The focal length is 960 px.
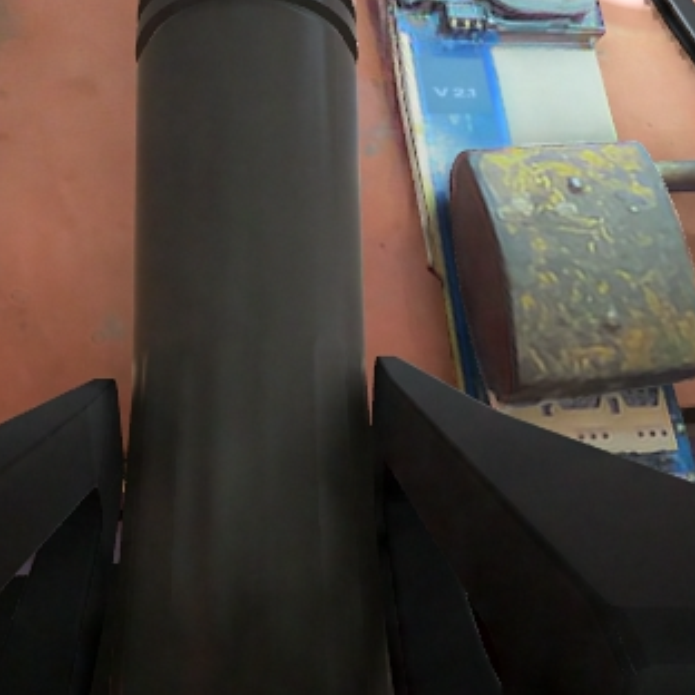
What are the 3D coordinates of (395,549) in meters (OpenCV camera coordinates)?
(0.005, 0.021, 0.103)

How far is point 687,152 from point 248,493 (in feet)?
0.531

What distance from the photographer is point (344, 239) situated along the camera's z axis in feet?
0.395

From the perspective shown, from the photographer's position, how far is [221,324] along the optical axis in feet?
0.359

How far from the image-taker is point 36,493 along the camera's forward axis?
82mm

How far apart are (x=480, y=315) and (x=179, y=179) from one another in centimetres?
7.9

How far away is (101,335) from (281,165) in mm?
67

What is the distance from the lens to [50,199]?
176mm

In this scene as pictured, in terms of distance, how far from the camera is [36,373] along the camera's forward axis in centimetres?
16.4

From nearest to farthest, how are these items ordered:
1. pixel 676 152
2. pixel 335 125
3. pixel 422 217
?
pixel 335 125, pixel 422 217, pixel 676 152

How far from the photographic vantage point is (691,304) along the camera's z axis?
18.3 cm

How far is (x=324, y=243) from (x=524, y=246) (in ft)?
0.225

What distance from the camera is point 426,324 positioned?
0.189m

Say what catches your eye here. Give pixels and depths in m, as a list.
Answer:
- weathered padlock (575, 228): 0.180 m

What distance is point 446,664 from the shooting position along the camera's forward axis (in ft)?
0.315

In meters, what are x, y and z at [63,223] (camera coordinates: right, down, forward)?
(-0.053, -0.023, 0.175)

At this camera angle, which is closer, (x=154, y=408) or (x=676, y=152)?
(x=154, y=408)

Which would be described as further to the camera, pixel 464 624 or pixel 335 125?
pixel 335 125
